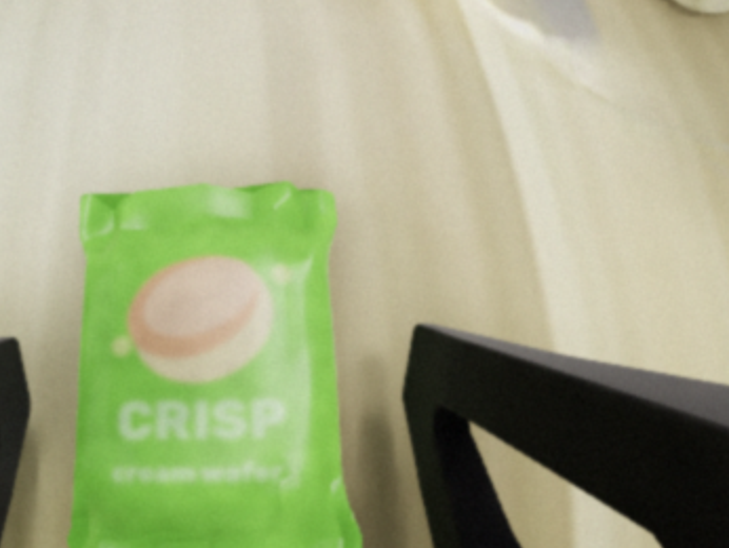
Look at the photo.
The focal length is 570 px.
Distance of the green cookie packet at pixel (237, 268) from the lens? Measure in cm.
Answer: about 9.6 centimetres
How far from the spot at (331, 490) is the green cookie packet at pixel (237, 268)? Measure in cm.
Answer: about 4.1 centimetres
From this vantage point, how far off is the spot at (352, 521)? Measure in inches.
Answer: about 3.4 inches
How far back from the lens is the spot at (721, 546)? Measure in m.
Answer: about 0.031 metres
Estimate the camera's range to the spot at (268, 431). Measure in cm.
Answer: about 8.7 centimetres
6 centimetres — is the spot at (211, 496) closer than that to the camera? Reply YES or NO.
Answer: NO
